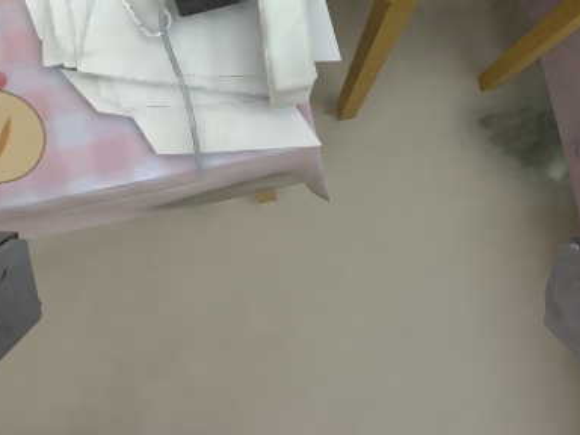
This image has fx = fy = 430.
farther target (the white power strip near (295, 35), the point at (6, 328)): white power strip near (295, 35)
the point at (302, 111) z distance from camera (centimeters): 33.7
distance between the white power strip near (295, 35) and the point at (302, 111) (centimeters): 7.3
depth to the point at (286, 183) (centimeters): 48.1
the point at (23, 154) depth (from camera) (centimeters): 33.2
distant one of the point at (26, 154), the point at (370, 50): point at (370, 50)
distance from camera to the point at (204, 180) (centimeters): 37.7
